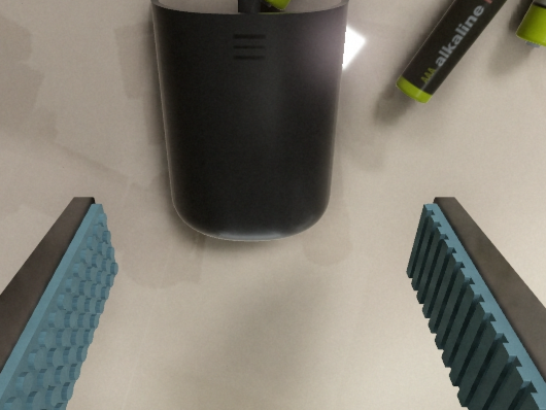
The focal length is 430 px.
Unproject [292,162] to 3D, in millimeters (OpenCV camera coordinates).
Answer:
(5, -12, 116)

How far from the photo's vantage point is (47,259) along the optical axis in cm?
8.3

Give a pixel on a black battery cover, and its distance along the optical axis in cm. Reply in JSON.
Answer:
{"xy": [270, 130], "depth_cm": 10.9}

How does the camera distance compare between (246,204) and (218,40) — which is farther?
(246,204)

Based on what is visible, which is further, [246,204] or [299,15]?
[246,204]

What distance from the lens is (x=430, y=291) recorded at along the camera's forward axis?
0.330 ft

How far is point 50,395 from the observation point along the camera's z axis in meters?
0.075

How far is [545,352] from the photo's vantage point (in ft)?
0.229

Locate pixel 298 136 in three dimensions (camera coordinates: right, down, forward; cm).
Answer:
(0.6, -1.8, 11.2)

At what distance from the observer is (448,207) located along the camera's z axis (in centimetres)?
10.1

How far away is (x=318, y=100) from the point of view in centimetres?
11.0

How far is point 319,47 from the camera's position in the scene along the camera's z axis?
0.102 meters

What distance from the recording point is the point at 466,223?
0.096m

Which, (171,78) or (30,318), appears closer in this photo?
(30,318)

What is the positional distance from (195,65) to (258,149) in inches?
1.03

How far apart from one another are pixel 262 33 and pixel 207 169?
39 millimetres

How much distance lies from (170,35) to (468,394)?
0.322 feet

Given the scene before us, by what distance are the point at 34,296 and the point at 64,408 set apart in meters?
0.022
